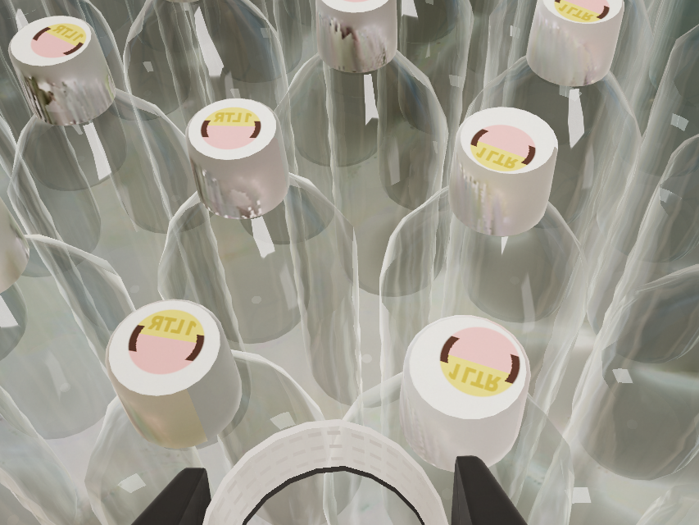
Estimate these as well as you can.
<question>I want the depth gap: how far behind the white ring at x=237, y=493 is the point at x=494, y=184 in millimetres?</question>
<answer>108</answer>
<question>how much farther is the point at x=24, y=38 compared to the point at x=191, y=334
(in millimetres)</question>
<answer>77</answer>
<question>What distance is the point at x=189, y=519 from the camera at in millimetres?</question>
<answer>99</answer>
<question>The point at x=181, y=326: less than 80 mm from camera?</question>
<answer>No</answer>
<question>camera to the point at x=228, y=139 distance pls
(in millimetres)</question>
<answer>237</answer>
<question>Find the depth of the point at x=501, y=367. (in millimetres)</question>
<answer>177</answer>
